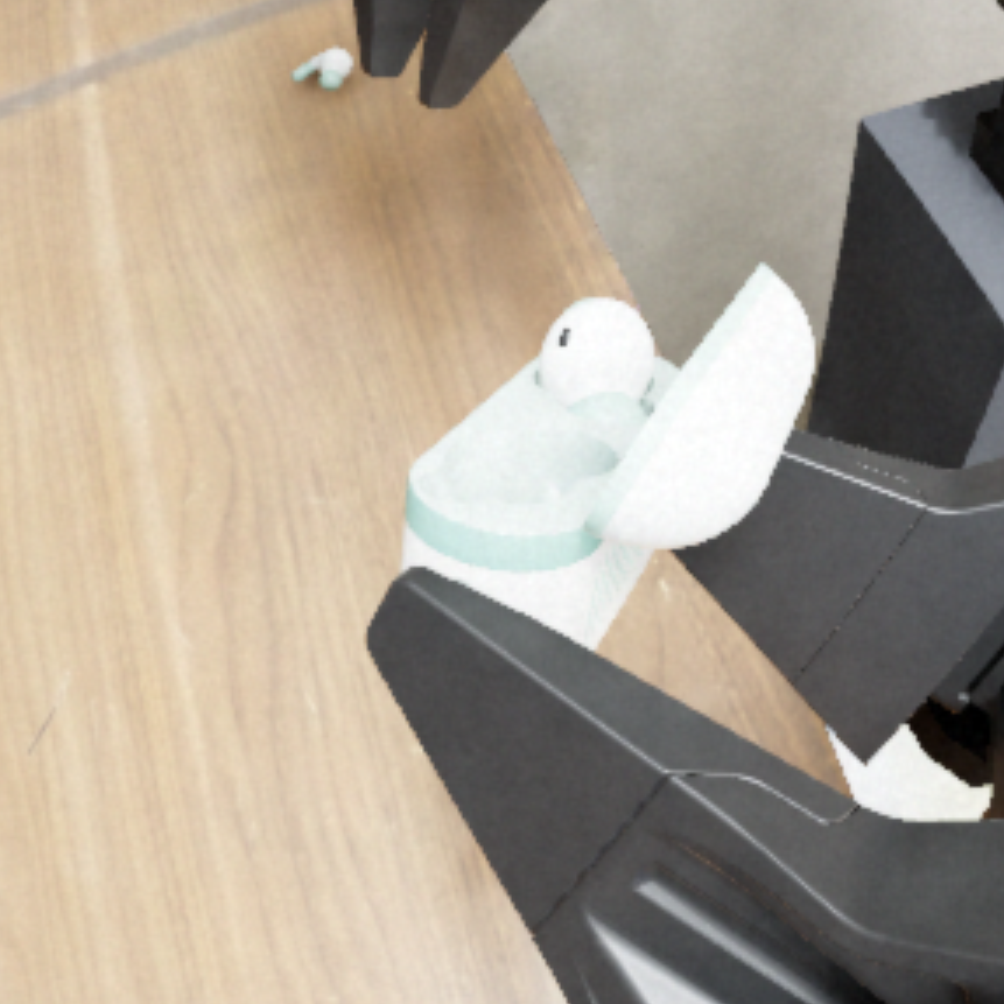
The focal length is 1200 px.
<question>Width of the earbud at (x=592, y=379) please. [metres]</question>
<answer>0.015 m.</answer>
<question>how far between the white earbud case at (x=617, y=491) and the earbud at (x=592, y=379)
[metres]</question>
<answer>0.040 m.</answer>
